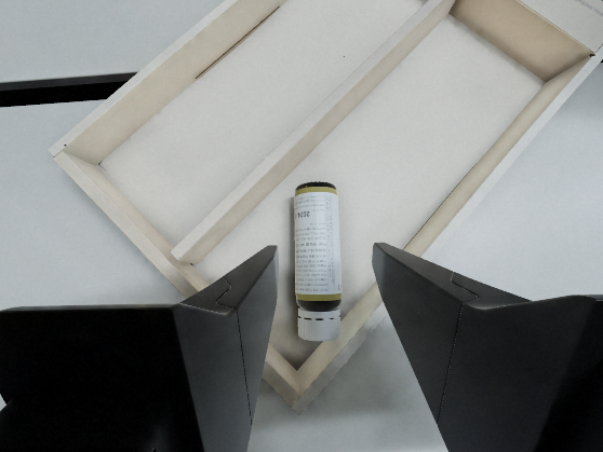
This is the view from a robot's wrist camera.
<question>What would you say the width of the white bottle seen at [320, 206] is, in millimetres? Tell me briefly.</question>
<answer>The width of the white bottle seen at [320, 206] is 23 mm.</answer>
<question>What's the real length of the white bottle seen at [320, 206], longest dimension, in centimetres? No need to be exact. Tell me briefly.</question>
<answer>In real life, the white bottle seen at [320, 206] is about 6 cm long.</answer>
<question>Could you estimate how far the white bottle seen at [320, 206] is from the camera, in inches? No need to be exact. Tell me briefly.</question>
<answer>From the lens, the white bottle seen at [320, 206] is about 5 in away.</answer>
